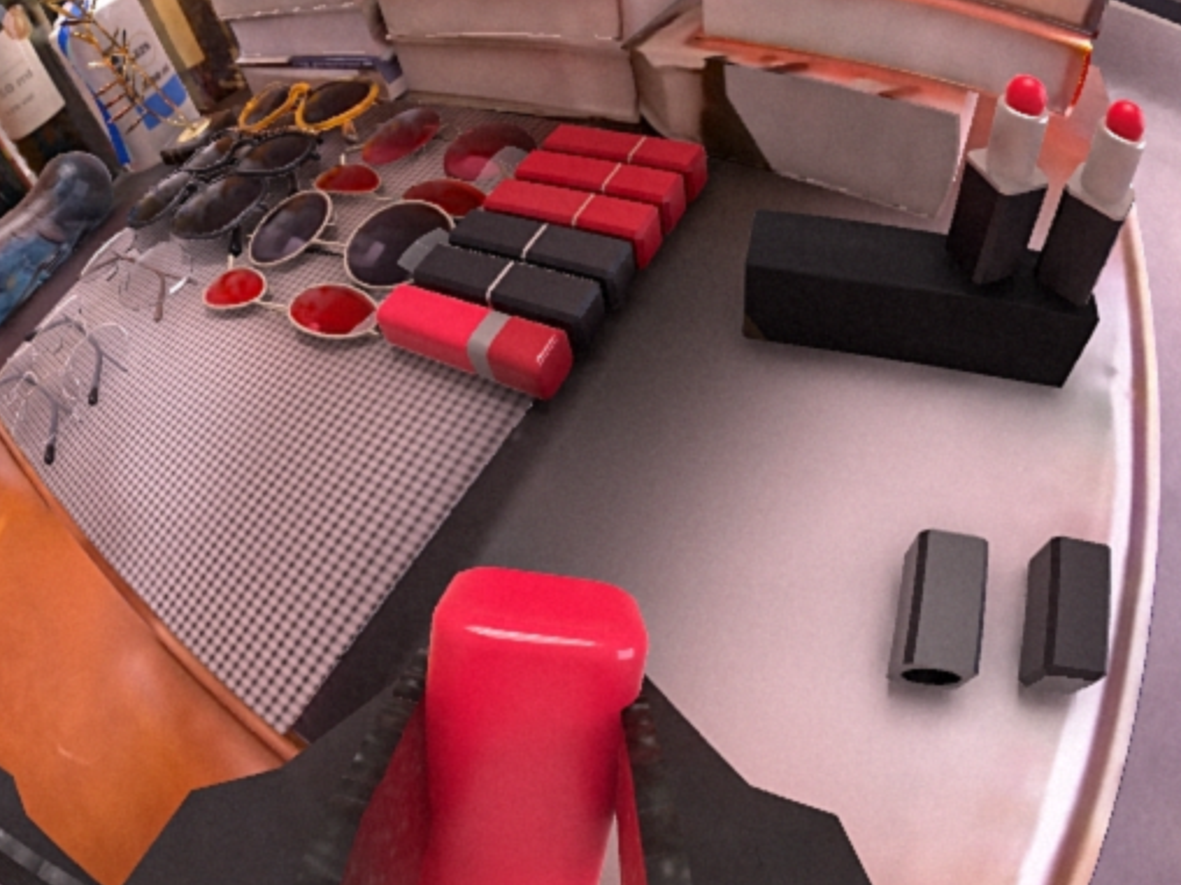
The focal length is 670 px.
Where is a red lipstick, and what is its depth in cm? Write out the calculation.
Location: (496, 349)
Opposite edges: (472, 336), (569, 371)
Size in the image = sqrt((569 - 472)^2 + (371 - 336)^2) = 103 px
Real size ≈ 3.6 cm
Depth = focal length * real size / size in the image = 670 * 3.6 / 103 = 23.4 cm
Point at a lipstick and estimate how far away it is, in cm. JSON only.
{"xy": [1003, 217], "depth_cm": 15.7}
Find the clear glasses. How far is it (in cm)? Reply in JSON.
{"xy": [56, 407], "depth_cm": 27.5}
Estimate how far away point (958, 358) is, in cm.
20.1
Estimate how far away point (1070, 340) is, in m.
0.175
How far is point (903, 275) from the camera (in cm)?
19.0
